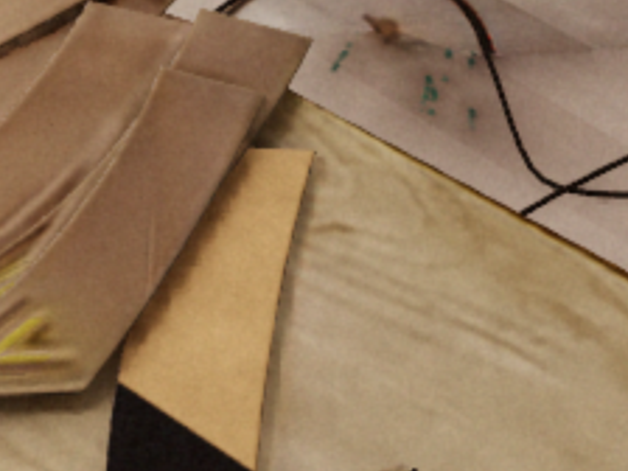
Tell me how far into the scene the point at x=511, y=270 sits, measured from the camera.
801 mm
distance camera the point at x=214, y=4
1664 mm
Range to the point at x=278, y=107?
833 mm
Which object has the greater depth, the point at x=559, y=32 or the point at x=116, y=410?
the point at x=559, y=32
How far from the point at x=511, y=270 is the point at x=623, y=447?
66 mm
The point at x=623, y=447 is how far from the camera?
761 mm
